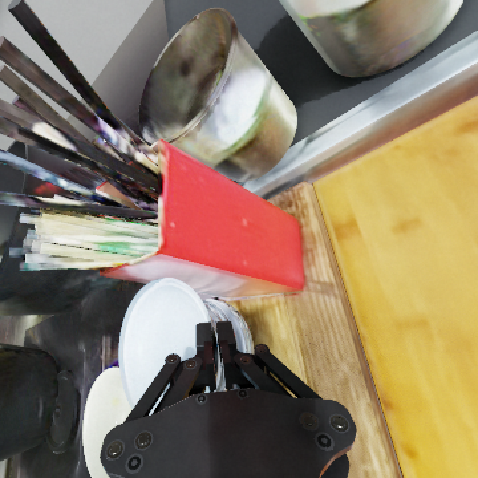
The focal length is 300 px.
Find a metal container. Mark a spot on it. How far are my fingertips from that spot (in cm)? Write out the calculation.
Where the fingertips would meet: at (213, 324), depth ~ 17.5 cm
Metal container: at (198, 77), depth ~ 32.5 cm
Forward = object depth - fingertip depth = 32.5 - 17.5 = 15.0 cm
Right of the fingertips ~ -1.1 cm
Down from the fingertips ~ -22.4 cm
Straight-line distance = sqrt(forward**2 + right**2 + down**2) = sqrt(15.0**2 + (-1.1)**2 + (-22.4)**2) = 27.0 cm
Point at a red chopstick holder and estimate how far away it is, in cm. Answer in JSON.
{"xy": [254, 247], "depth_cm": 22.4}
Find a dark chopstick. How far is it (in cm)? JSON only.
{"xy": [23, 9], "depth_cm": 10.1}
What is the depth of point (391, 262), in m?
0.245
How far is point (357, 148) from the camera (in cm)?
28.3
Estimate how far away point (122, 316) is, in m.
0.453
